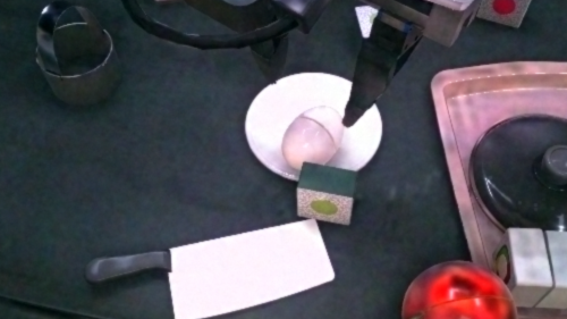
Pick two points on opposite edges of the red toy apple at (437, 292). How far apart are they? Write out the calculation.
True size ≈ 5.4 cm
Edge pixels: (403, 301), (498, 277)
Size in pixels = √((498 - 403)² + (301 - 277)²) = 98 px
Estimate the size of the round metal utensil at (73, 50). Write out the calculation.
True size ≈ 7.5 cm
Edge pixels: (48, 5), (102, 100)
Size in pixels = √((102 - 48)² + (100 - 5)²) = 109 px
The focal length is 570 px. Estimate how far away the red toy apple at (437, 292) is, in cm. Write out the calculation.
Distance = focal length · true size / size in pixels = 570 · 5.4 / 98 = 31.4 cm
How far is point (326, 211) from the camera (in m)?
0.38
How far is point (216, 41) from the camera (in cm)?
20.2
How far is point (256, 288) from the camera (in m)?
0.36
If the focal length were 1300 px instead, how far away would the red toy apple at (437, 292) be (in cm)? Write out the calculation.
Distance = focal length · true size / size in pixels = 1300 · 5.4 / 98 = 71.6 cm
